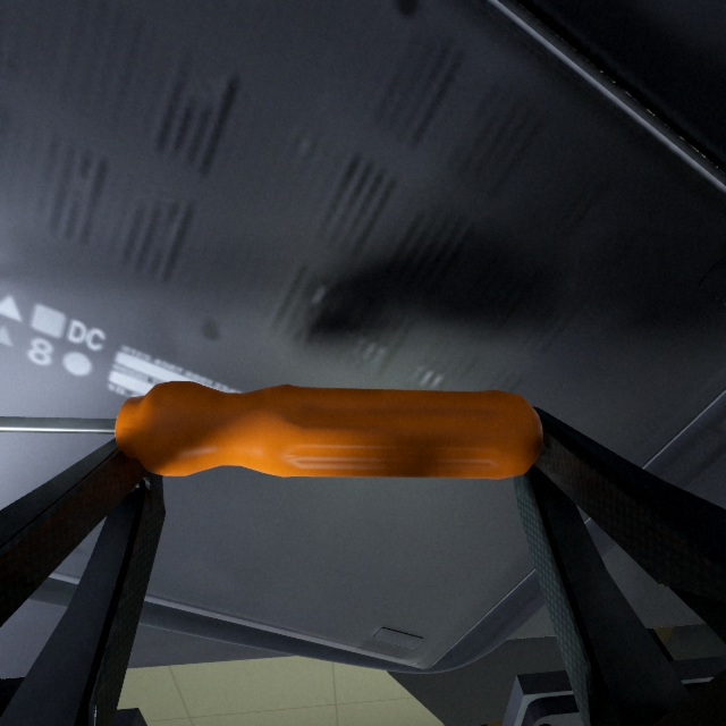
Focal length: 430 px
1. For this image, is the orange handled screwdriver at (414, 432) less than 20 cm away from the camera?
yep
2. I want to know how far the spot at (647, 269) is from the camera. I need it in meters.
0.120
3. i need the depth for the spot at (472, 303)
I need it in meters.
0.122
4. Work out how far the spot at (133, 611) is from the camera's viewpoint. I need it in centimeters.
8.5
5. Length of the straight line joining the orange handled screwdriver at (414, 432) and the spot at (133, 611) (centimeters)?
6.6
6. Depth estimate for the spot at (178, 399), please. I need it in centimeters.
8.2
